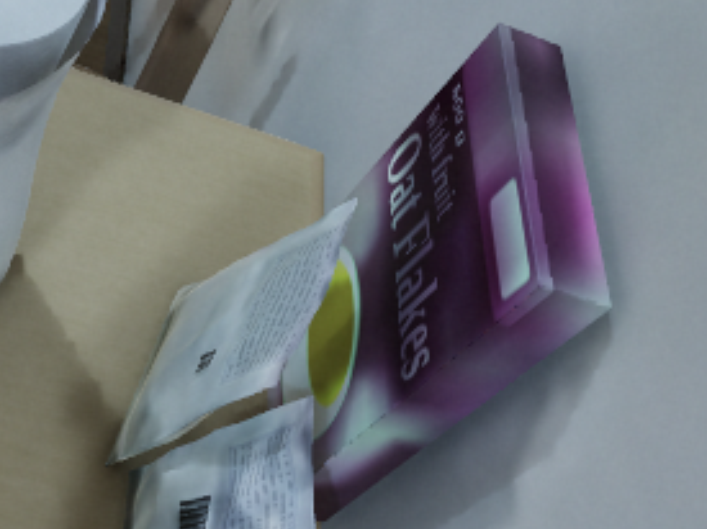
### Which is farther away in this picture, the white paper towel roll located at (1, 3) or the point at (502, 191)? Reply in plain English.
The point at (502, 191) sits farther back.

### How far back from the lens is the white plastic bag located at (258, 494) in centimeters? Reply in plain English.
Close to 67.8 centimeters.

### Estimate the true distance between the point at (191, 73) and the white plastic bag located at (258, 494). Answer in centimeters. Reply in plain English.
My estimate is 59.2 centimeters.

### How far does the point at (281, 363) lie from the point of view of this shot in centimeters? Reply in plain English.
66.8 centimeters, roughly.

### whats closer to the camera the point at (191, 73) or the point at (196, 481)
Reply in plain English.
It looks like the point at (196, 481) is nearer.

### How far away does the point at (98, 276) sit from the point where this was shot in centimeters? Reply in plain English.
The camera is 86.2 centimeters from the point at (98, 276).

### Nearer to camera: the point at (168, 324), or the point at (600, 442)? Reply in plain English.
The nearer one is the point at (600, 442).

